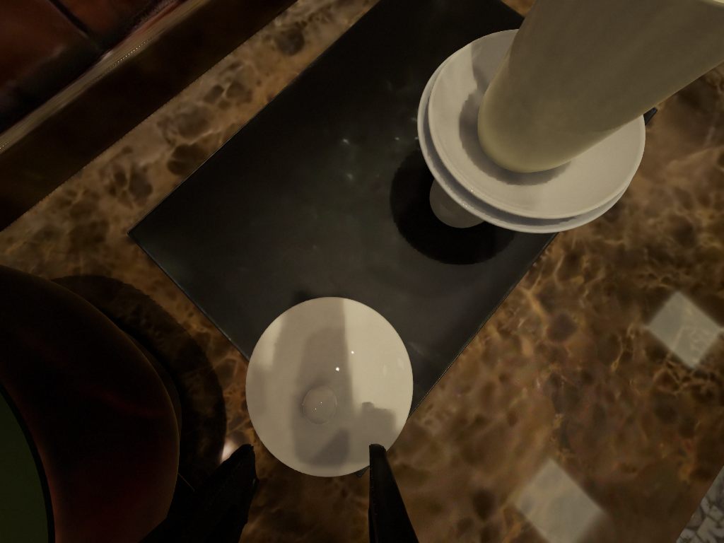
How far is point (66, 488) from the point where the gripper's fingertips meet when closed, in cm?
13.8

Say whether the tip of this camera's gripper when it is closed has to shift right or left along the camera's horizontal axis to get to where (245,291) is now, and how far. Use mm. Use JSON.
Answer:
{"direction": "left", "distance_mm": 119}

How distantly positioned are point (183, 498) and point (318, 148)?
407 millimetres

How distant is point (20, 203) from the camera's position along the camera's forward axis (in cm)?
27.2

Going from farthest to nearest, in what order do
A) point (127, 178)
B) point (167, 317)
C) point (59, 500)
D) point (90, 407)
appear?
1. point (127, 178)
2. point (167, 317)
3. point (90, 407)
4. point (59, 500)

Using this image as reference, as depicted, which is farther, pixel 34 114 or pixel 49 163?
pixel 49 163

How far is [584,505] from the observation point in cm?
23.4

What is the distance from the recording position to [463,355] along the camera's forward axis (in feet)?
0.84

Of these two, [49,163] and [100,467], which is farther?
[49,163]

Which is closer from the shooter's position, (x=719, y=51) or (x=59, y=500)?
(x=719, y=51)

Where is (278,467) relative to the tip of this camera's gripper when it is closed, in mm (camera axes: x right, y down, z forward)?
(-73, 145, 159)

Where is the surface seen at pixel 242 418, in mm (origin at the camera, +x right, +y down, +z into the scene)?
(-133, 164, 246)

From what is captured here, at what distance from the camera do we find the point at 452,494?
23.5 cm

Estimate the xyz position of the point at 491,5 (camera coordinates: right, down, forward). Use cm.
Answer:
(19.0, -39.2, 32.6)

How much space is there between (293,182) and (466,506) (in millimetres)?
415

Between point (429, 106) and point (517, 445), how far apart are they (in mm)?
341

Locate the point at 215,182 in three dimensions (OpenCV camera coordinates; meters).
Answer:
(-0.187, -0.114, 0.282)

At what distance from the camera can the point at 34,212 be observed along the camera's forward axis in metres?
0.28

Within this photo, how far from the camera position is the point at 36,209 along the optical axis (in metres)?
0.28

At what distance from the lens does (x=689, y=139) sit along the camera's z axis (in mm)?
300

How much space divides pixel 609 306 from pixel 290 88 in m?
0.49

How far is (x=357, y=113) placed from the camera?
0.30 meters

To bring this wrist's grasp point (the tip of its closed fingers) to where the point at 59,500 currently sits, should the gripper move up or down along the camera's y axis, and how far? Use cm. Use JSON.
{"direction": "down", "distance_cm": 4.3}

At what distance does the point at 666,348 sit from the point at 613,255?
4.70 inches

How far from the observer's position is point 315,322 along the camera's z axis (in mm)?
127

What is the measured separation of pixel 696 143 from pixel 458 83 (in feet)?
1.32

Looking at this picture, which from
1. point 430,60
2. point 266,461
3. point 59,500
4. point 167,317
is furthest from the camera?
point 430,60
